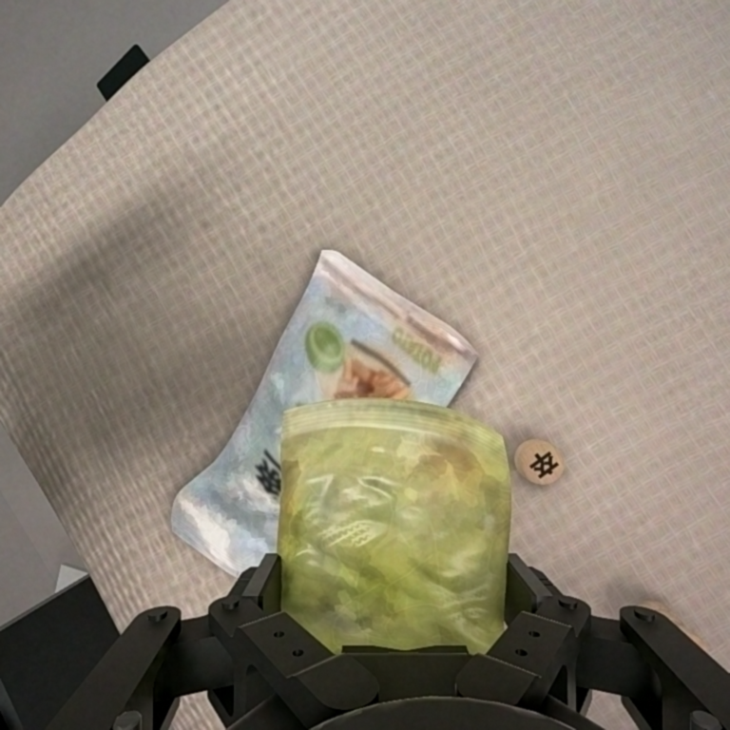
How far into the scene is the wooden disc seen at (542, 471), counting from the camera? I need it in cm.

25.5 centimeters

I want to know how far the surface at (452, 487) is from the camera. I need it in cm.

16.0 centimeters

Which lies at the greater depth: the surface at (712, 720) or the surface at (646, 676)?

the surface at (646, 676)

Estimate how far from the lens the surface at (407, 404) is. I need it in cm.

17.1 centimeters

